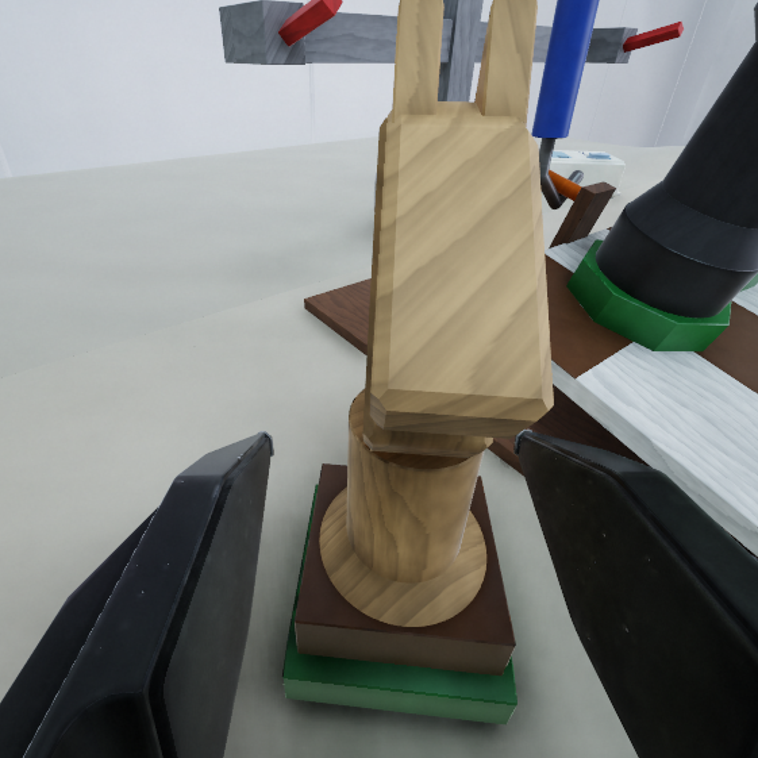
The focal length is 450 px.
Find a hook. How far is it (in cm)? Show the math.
Pixel: (576, 39)
Edge pixels: (547, 49), (586, 56)
Apparent size = √((586 − 547)² + (56 − 49)²) = 40 px
Real size ≈ 1.3 cm
Depth = focal length × real size / apparent size = 450 × 1.3 / 40 = 14.6 cm
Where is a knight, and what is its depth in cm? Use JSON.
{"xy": [376, 568], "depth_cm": 8.5}
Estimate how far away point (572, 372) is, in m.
0.13
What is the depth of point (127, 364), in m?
0.19
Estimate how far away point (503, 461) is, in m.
0.15
